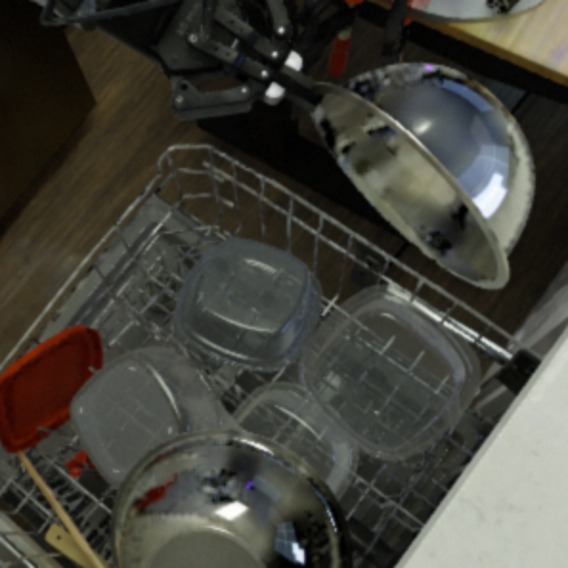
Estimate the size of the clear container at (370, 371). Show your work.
Actual span ≈ 18.1 cm
Edge pixels: (330, 314), (447, 431)
Apparent span = √((447 − 330)² + (431 − 314)²) = 165 px
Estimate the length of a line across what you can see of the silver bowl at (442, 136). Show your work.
Actual span ≈ 15.4 cm
Edge pixels: (359, 76), (519, 236)
Apparent span = √((519 − 359)² + (236 − 76)²) = 226 px
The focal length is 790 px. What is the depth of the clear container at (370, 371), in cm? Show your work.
Distance from the camera = focal length × actual span ÷ apparent span = 790 × 18.1 ÷ 165 = 86.7 cm
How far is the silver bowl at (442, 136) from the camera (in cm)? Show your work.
Distance from the camera = focal length × actual span ÷ apparent span = 790 × 15.4 ÷ 226 = 53.8 cm
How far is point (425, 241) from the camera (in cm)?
65.5
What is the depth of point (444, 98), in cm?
50.8
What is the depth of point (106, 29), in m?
0.587
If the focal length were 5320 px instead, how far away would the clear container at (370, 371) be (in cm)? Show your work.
Distance from the camera = focal length × actual span ÷ apparent span = 5320 × 18.1 ÷ 165 = 583.6 cm
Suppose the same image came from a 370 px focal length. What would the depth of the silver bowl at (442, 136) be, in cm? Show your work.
Distance from the camera = focal length × actual span ÷ apparent span = 370 × 15.4 ÷ 226 = 25.2 cm
